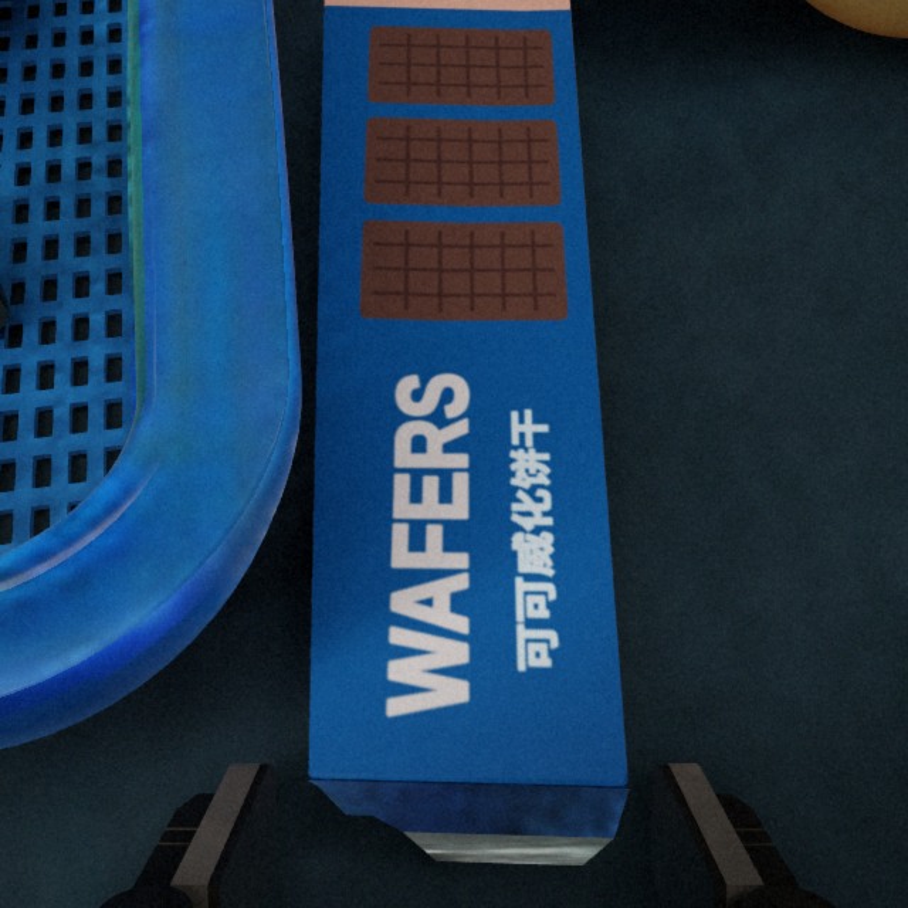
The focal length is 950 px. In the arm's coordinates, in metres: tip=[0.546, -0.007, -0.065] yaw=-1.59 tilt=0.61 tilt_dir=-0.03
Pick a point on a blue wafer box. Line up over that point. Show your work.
Blue wafer box: at (450, 186)
Spot straight below the gripper: (462, 822)
Offset right in the picture ≈ -0.003 m
Offset up in the picture ≈ 0.108 m
Picture right, in the arm's axes = (cos(yaw), sin(yaw)) = (cos(-1.59), sin(-1.59)) = (-0.019, -1.000)
Picture up, in the arm's axes = (-sin(yaw), cos(yaw)) = (1.000, -0.019)
Move = offset right × picture right + offset up × picture up = -0.003 × (-0.019, -1.000) + 0.108 × (1.000, -0.019) = (0.108, 0.001) m
Goal = tip + move = (0.546, -0.007) + (0.108, 0.001) = (0.654, -0.006) m
Length of the move = √(0.108² + 0.001²) = 0.108 m
Lined up already (within 0.02 m)? 0.108 ≥ 0.02, so no
